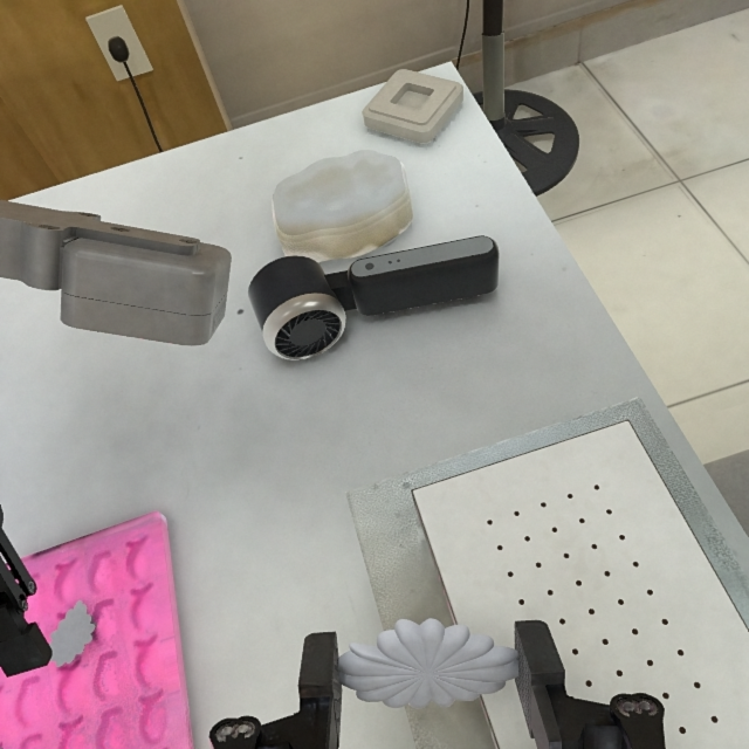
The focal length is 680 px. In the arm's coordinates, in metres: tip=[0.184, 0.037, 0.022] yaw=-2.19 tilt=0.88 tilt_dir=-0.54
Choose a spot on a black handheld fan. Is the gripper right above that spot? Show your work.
Black handheld fan: pixel (283, 302)
Spot straight below the gripper: (451, 717)
Error right in the picture ≈ -0.083 m
Error up in the picture ≈ 0.252 m
Picture right, in the arm's axes = (cos(yaw), sin(yaw)) = (cos(-2.19), sin(-2.19)) = (-0.580, -0.814)
Picture up, in the arm's axes = (-sin(yaw), cos(yaw)) = (0.814, -0.580)
Move = error right × picture right + error up × picture up = -0.083 × (-0.580, -0.814) + 0.252 × (0.814, -0.580) = (0.253, -0.079) m
Goal = tip + move = (0.184, 0.037) + (0.253, -0.079) = (0.437, -0.042) m
Distance to move = √(0.253² + (-0.079)²) = 0.265 m
Lined up (within 0.02 m)? 0.265 ≥ 0.02, so no
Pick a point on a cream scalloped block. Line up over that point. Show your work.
Cream scalloped block: pixel (316, 220)
Spot straight below the gripper: (451, 717)
Error right in the picture ≈ -0.065 m
Error up in the picture ≈ 0.344 m
Picture right, in the arm's axes = (cos(yaw), sin(yaw)) = (cos(-2.19), sin(-2.19)) = (-0.580, -0.814)
Picture up, in the arm's axes = (-sin(yaw), cos(yaw)) = (0.814, -0.580)
Move = error right × picture right + error up × picture up = -0.065 × (-0.580, -0.814) + 0.344 × (0.814, -0.580) = (0.318, -0.147) m
Goal = tip + move = (0.184, 0.037) + (0.318, -0.147) = (0.502, -0.110) m
Distance to move = √(0.318² + (-0.147)²) = 0.350 m
Lined up to begin with (within 0.02 m)? 0.350 ≥ 0.02, so no
